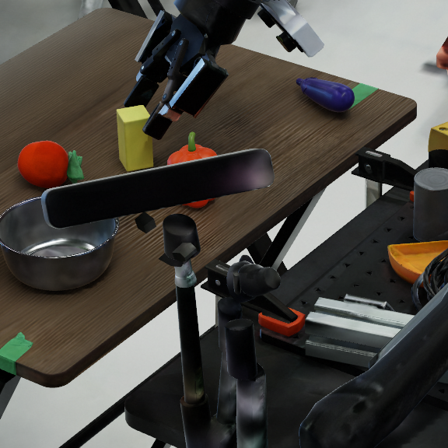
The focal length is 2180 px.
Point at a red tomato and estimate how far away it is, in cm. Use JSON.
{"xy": [57, 166], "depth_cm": 221.1}
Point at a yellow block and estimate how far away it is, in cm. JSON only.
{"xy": [132, 131], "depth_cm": 223.5}
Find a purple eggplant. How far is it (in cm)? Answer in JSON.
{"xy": [336, 102], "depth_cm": 233.8}
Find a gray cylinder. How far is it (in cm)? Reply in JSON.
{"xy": [434, 183], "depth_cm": 207.9}
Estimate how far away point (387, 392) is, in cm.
181.9
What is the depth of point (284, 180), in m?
2.242
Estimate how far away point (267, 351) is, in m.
1.968
